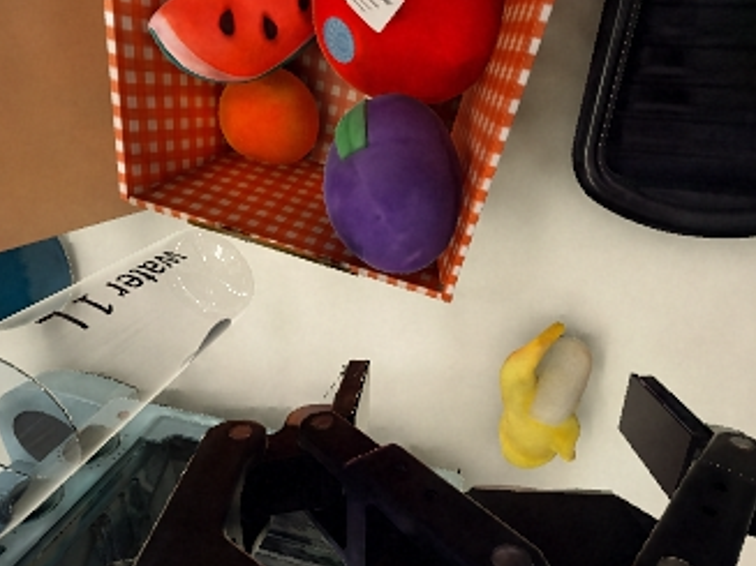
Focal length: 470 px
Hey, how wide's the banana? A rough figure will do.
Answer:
0.05 m
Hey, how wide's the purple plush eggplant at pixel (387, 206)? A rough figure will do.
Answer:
0.06 m
